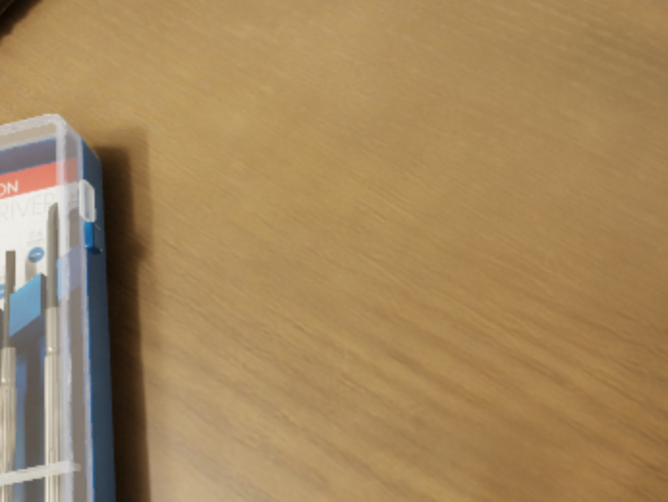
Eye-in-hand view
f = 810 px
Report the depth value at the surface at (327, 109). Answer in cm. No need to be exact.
21cm.

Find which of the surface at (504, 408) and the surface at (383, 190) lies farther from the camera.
The surface at (383, 190).

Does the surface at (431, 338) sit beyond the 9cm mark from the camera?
Yes.

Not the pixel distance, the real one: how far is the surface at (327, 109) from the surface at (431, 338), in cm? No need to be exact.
7cm.

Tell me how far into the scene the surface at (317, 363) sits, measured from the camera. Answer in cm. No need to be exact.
18cm.

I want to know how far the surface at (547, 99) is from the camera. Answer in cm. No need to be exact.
20cm.

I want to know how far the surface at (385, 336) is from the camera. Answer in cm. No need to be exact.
18cm.

